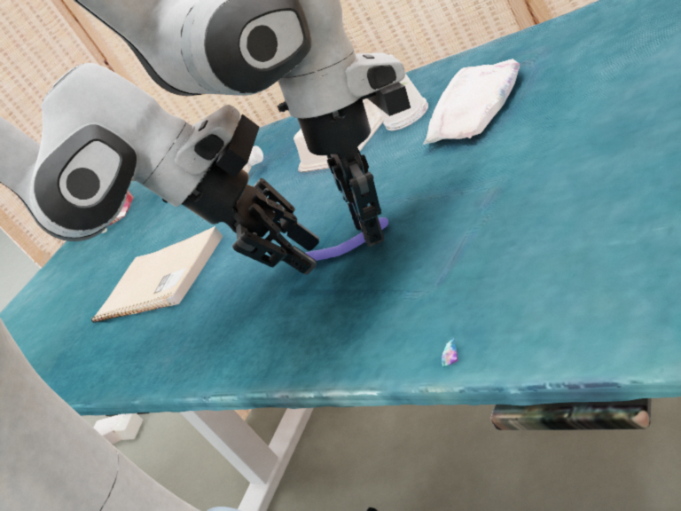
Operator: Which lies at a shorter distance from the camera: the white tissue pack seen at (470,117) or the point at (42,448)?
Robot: point at (42,448)
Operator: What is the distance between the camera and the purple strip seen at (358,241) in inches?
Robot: 33.0
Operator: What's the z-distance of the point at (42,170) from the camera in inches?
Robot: 27.6
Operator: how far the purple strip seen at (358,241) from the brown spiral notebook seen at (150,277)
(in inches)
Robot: 16.4
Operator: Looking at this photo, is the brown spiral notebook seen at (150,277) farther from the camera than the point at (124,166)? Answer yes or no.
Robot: yes
